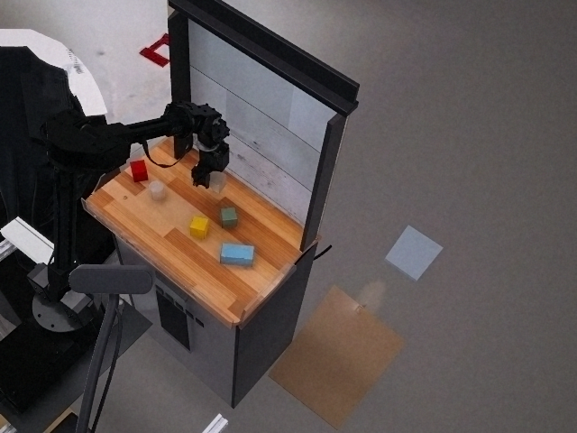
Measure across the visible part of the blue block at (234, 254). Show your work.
Actual span ≈ 5.9 cm
Endpoints: (221, 253), (253, 256)
Span in pixels = √((253 - 221)² + (256 - 253)²) = 32 px
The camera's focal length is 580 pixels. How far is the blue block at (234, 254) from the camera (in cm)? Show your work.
Distance = focal length · actual span / span in pixels = 580 · 5.9 / 32 = 106.9 cm
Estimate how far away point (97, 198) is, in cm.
114.0
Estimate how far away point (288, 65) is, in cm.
87.0
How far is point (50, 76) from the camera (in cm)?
133.7
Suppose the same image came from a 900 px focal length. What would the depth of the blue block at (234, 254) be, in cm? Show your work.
Distance = focal length · actual span / span in pixels = 900 · 5.9 / 32 = 165.9 cm
